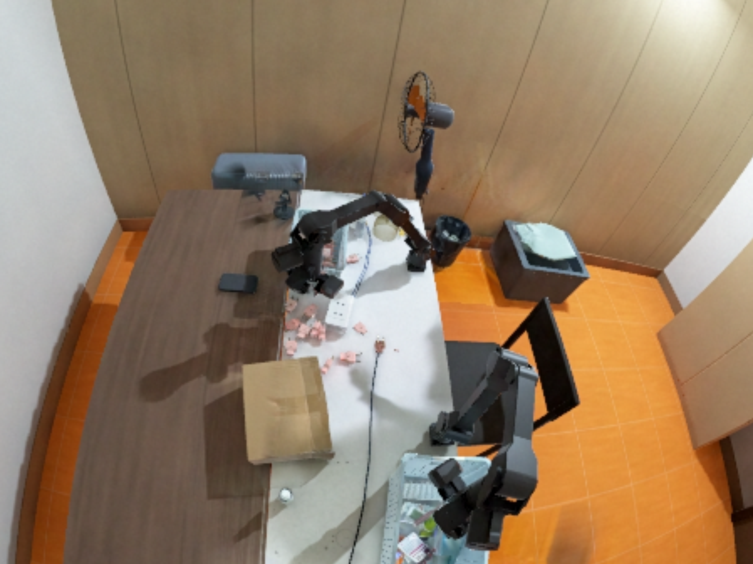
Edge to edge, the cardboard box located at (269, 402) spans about 20 centimetres.
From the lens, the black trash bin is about 216 centimetres away.
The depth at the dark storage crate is 203 centimetres.
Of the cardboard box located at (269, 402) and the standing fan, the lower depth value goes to the cardboard box.
